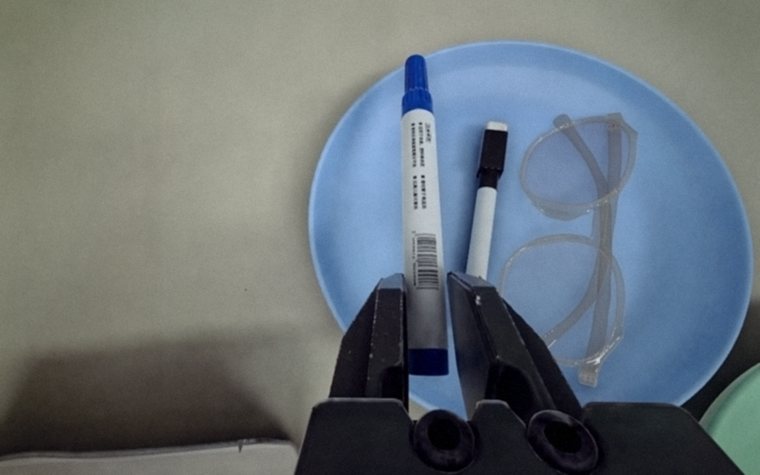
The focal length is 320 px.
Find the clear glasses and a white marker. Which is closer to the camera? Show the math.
Clear glasses: at (578, 332), depth ~ 12.7 cm
White marker: at (431, 362), depth ~ 9.2 cm
Comparison: 9.2 < 12.7
Answer: white marker
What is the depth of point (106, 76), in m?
0.217
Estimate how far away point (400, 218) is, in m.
0.168
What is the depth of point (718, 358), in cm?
11.9
